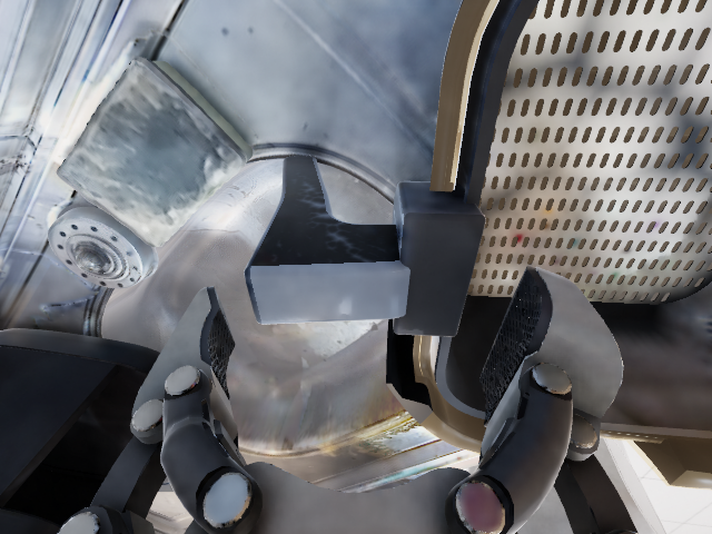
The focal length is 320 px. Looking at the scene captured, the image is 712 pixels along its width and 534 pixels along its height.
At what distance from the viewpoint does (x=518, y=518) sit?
53mm

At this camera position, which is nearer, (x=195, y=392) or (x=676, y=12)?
(x=195, y=392)

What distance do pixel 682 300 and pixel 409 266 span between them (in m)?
0.26

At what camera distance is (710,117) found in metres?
0.17

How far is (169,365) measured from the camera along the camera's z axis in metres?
0.09

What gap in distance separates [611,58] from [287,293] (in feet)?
0.65

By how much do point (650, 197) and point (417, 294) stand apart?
185mm

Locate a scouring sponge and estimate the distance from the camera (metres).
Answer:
(137, 128), 0.204 metres

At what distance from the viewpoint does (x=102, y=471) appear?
0.45 metres

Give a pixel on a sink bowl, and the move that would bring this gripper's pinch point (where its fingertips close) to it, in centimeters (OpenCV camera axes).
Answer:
(348, 436), offset (-1.2, 21.7, 28.9)

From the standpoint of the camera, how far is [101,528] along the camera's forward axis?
0.209 ft

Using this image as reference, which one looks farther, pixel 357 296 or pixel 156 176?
pixel 156 176

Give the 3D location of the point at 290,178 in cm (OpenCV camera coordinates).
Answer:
(-3.8, -5.1, 18.5)

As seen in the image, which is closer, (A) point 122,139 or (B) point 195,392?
(B) point 195,392

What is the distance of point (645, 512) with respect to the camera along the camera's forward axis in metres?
0.41

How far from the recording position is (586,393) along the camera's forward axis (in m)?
0.08

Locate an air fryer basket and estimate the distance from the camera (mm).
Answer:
(300,267), 113 mm

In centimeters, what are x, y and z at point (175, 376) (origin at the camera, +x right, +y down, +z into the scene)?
(-4.4, 2.7, 7.9)

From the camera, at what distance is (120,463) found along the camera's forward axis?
0.251 feet

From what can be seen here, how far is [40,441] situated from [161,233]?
0.19 meters
